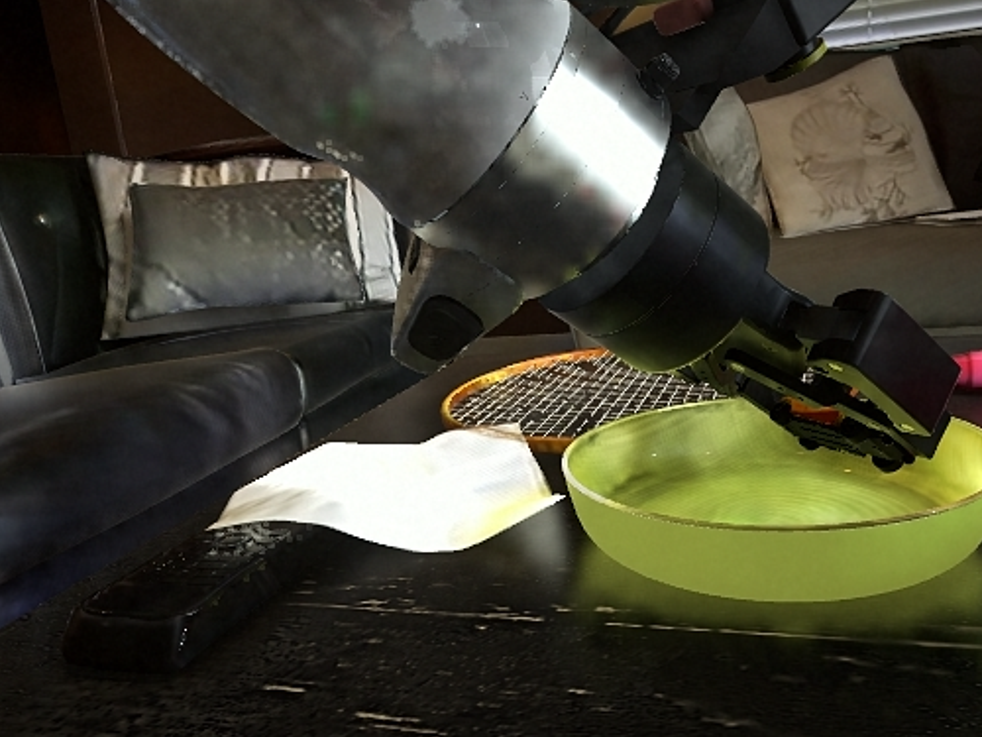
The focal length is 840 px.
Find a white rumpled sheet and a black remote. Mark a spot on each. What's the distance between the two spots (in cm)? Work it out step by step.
White rumpled sheet: pixel (486, 462), depth ≈ 48.7 cm
Black remote: pixel (191, 586), depth ≈ 33.1 cm
Difference across the image ≈ 11.9 cm
Depth difference = 48.7 - 33.1 = 15.6 cm
Distance = √(difference across the image² + depth difference²) = √(11.9² + 15.6²) = 19.6 cm
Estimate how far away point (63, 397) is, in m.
1.039
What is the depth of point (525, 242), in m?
0.262
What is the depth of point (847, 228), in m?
1.822
